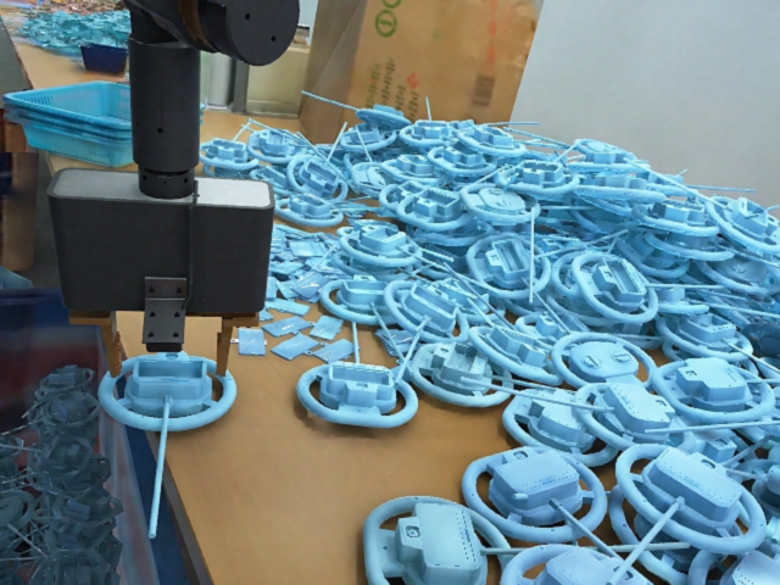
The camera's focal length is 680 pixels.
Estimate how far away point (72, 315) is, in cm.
48.3
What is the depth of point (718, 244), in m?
0.830
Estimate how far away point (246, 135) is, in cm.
142.4
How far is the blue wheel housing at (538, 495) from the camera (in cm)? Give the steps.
True size ≈ 10.5 cm
Endpoints: (461, 479), (606, 509)
Size in pixels = √((606 - 461)² + (509 - 479)²) = 148 px
Distance from the camera = focal length · true size / size in pixels = 680 · 10.5 / 148 = 48.2 cm
